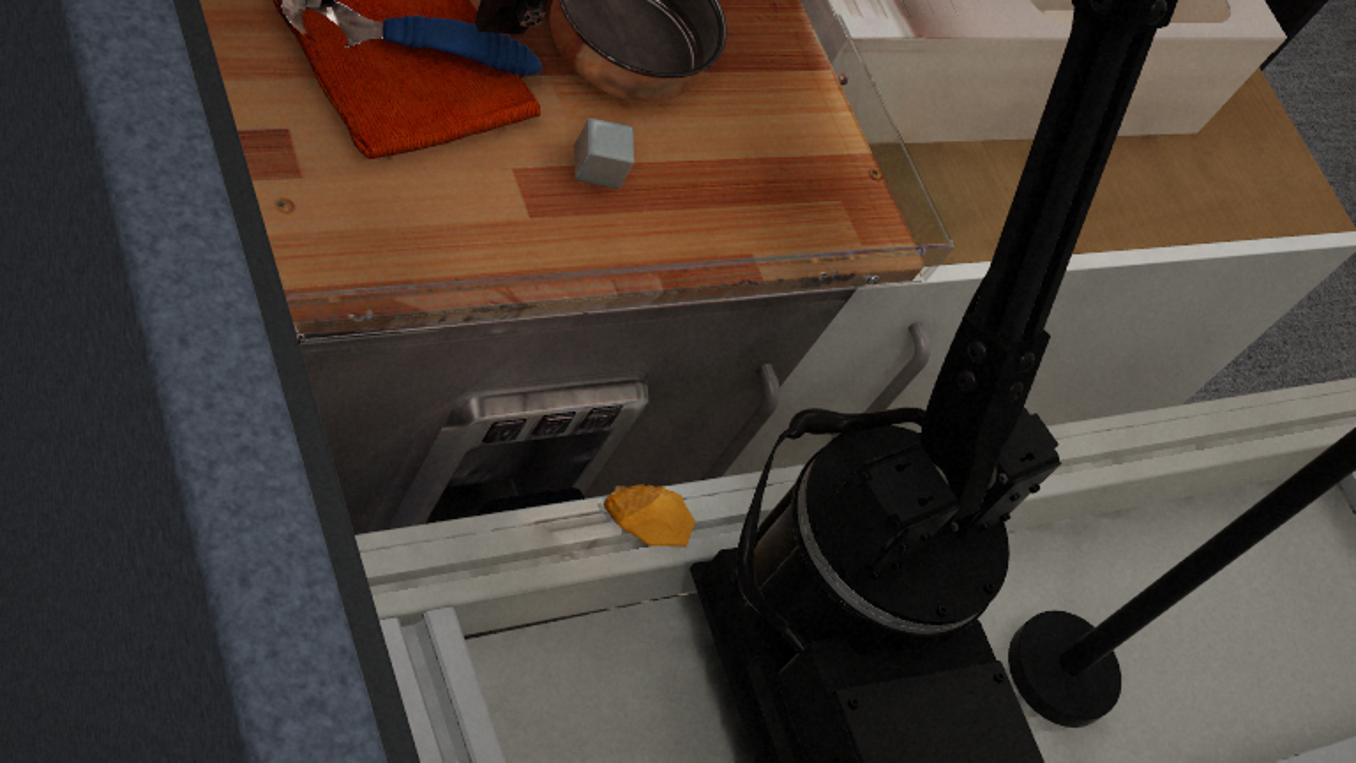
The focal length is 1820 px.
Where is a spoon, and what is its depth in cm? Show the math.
Position in the image: (459, 34)
Edges: (284, 13), (536, 56)
Apparent size = sqrt((536 - 284)^2 + (56 - 13)^2) = 256 px
Actual size: about 13.0 cm
Distance = focal length * actual size / apparent size = 1820 * 13.0 / 256 = 92.4 cm
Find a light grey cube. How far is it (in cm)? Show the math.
Position in the image: (594, 145)
Edges: (597, 185), (610, 121)
Apparent size = sqrt((610 - 597)^2 + (185 - 121)^2) = 65 px
Actual size: about 3.3 cm
Distance = focal length * actual size / apparent size = 1820 * 3.3 / 65 = 92.4 cm
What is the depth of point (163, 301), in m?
0.44
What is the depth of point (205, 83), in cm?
63.7
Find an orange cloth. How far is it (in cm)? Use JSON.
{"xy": [385, 76], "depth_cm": 91.3}
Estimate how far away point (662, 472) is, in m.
1.17
